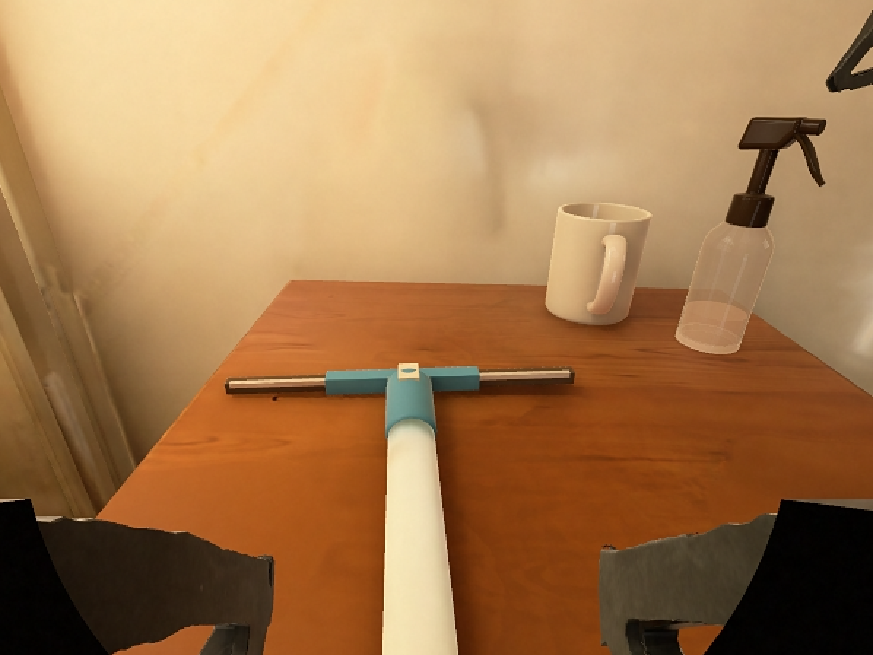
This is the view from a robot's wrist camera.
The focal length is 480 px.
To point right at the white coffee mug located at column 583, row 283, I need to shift 16 cm right and 13 cm up.
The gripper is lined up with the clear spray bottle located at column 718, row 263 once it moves 24 cm right and 13 cm up.
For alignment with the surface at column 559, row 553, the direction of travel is right.
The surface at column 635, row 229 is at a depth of 42 cm.
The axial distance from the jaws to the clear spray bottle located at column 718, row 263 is 29 cm.
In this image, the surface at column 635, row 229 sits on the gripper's right.
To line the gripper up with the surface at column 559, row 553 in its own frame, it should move 7 cm right and 4 cm down.
